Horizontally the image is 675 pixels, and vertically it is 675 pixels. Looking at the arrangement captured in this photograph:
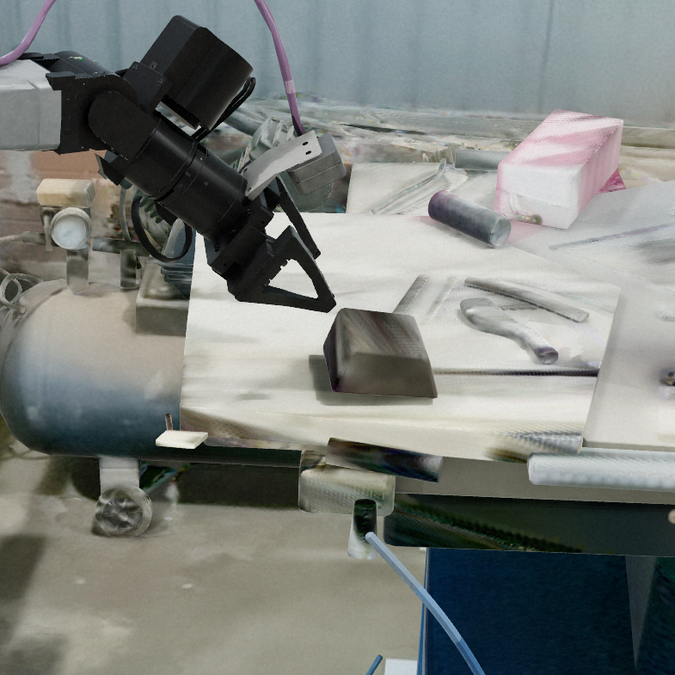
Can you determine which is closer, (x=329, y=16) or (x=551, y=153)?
(x=551, y=153)

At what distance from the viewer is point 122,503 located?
2504 millimetres

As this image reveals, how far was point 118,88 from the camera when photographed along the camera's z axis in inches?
42.24

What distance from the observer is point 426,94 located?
272.7 centimetres

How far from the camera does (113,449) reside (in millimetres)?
2482

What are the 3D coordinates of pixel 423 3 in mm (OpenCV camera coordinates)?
(152, -594, 2650)

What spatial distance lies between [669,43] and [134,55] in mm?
963

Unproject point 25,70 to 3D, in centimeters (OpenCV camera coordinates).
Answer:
(-22.1, -18.9, 105.2)

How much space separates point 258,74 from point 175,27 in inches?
63.69

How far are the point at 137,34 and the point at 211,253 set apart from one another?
5.372 ft

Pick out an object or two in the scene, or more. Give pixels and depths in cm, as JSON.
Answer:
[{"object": "thin curved cable", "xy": [469, 660], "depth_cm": 124.9}, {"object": "pink box", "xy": [561, 155], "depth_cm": 163.4}, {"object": "dark cylinder", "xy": [468, 216], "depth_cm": 153.1}, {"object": "thin grey bar", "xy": [549, 303], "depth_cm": 140.2}, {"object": "dark block", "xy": [359, 356], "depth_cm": 120.5}]

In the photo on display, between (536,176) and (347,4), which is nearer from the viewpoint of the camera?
(536,176)

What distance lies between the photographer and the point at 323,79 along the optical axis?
8.936ft

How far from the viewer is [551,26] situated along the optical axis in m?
2.658

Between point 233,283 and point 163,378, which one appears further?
point 163,378

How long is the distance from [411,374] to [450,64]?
1577 mm

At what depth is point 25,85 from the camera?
40.75 inches

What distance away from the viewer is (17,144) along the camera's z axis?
1048mm
